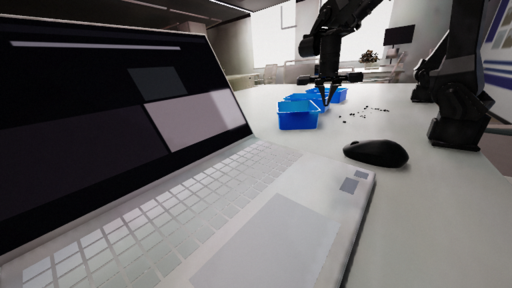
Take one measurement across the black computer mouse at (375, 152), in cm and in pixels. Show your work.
Actual size: about 4.9 cm
Edges: (374, 165), (378, 138)
Size in the image = sqrt((378 - 374)^2 + (165 - 138)^2) = 27 px
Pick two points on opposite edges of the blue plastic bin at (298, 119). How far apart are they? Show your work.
Actual size: about 11.2 cm
Edges: (278, 115), (318, 115)
Size in the image = 318 - 278 = 40 px
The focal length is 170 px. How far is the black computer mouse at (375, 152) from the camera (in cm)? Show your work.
Distance = focal length * actual size / size in the image = 170 * 4.9 / 27 = 30.9 cm
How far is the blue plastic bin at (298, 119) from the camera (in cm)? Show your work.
Distance = focal length * actual size / size in the image = 170 * 11.2 / 40 = 47.6 cm
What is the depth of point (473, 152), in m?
0.319
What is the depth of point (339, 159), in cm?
33.0
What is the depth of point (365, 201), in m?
0.211
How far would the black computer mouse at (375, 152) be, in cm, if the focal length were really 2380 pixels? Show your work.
Distance = focal length * actual size / size in the image = 2380 * 4.9 / 27 = 431.9 cm
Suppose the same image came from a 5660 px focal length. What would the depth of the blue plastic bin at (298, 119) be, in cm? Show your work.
Distance = focal length * actual size / size in the image = 5660 * 11.2 / 40 = 1584.8 cm
